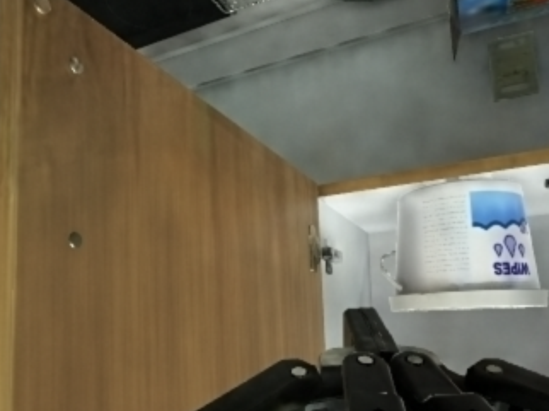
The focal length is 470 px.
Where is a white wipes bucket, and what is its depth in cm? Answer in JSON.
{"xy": [459, 217], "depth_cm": 57.1}
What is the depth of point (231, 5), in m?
1.003
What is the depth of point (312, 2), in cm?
100.7
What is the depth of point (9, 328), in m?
0.221
